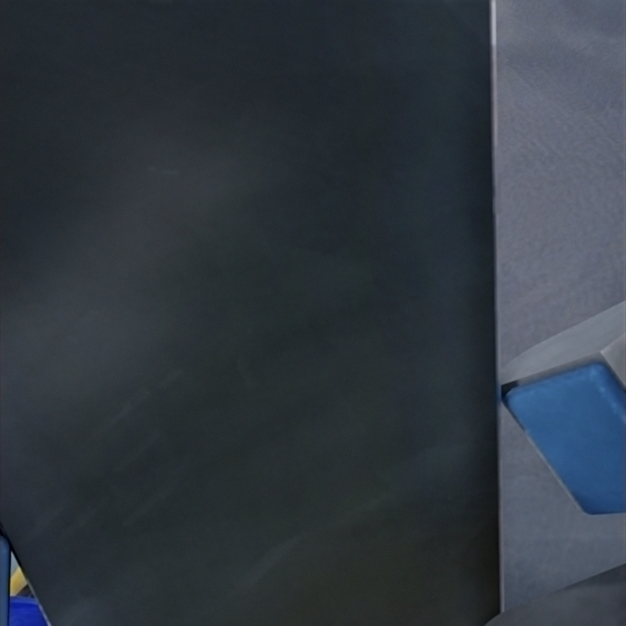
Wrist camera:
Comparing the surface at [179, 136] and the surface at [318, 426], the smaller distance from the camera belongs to the surface at [179, 136].
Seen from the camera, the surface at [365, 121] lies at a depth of 0.076 m.
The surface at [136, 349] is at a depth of 0.084 m.
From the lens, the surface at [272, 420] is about 0.092 m away.
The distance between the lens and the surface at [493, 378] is 0.094 m.
